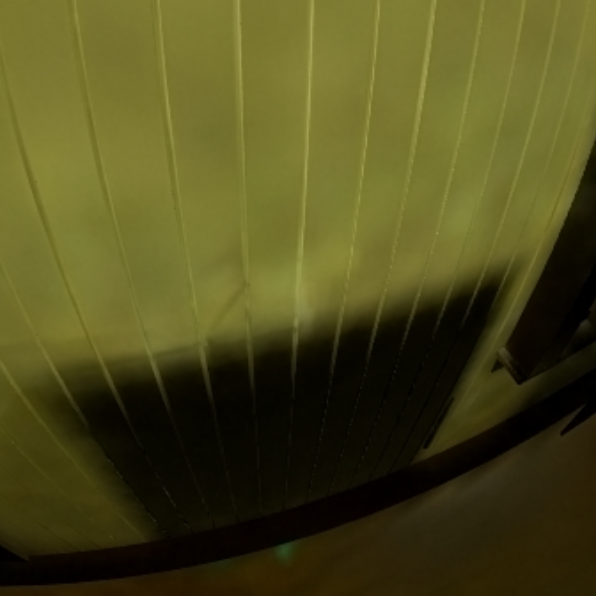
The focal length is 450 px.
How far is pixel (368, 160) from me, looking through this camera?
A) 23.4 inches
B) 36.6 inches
A) 23.4 inches
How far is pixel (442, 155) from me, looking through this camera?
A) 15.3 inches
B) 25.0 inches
B) 25.0 inches
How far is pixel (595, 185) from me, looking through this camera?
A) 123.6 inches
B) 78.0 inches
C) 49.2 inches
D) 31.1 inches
D) 31.1 inches
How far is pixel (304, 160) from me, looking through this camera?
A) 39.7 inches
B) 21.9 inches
B) 21.9 inches
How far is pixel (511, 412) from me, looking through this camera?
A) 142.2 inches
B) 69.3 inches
B) 69.3 inches
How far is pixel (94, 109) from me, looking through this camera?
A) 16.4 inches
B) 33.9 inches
A) 16.4 inches
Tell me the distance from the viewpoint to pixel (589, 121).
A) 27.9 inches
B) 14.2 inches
A) 27.9 inches
